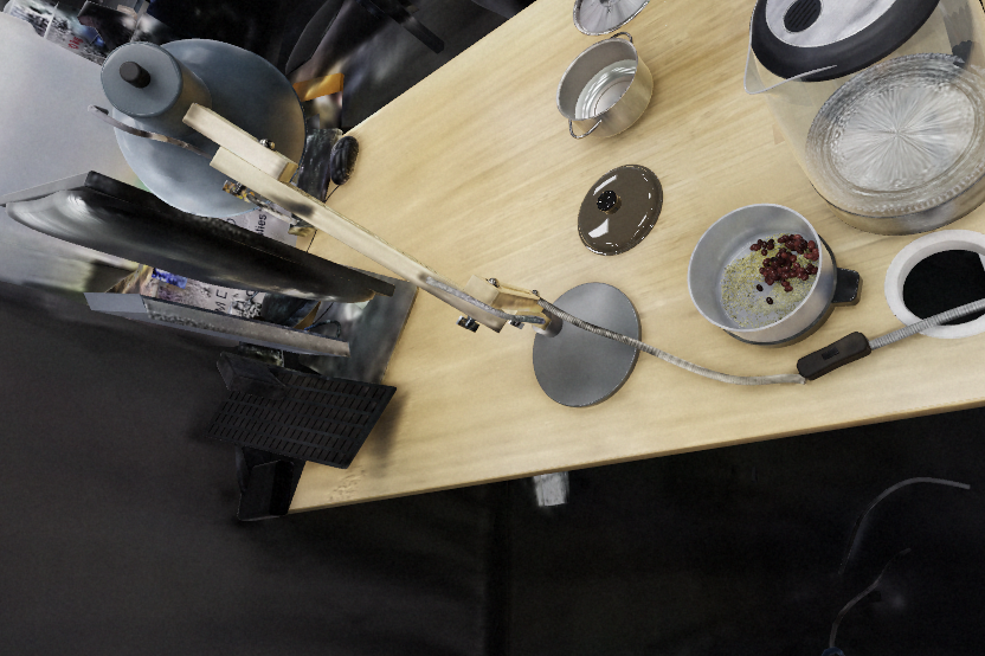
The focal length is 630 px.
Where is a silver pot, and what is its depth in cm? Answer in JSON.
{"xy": [594, 97], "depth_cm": 86.4}
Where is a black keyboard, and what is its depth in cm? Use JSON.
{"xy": [302, 418], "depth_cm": 98.0}
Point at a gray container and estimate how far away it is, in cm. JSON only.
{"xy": [758, 219], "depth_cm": 60.9}
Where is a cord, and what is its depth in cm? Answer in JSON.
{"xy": [811, 365], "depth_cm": 55.1}
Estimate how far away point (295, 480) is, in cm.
102.1
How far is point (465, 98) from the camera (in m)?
1.077
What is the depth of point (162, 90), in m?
0.431
